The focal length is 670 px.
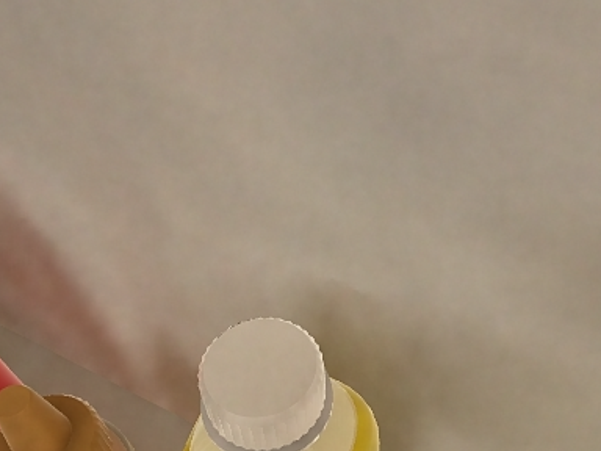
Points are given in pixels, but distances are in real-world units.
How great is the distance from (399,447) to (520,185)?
15.8 cm

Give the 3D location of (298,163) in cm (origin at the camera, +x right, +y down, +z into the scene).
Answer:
(0.0, -1.6, 17.6)

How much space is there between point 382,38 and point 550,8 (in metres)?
0.035

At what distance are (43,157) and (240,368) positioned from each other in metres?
0.131

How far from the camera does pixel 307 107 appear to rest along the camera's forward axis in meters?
0.160

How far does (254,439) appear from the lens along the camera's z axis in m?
0.156

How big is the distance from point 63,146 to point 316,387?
5.18 inches

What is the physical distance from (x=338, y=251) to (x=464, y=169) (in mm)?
56

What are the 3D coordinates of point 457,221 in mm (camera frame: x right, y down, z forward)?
(39, -1, 159)

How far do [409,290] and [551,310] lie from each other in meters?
0.041

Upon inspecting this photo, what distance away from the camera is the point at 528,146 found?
13.4cm

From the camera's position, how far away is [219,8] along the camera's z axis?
154mm

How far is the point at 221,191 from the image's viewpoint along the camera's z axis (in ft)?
0.670

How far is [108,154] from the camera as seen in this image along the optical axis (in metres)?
0.223

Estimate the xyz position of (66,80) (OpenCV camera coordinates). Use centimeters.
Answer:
(-6.8, -4.2, 20.6)

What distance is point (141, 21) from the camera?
0.559 feet

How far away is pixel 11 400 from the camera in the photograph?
23.0 cm

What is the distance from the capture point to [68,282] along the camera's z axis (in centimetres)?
32.4
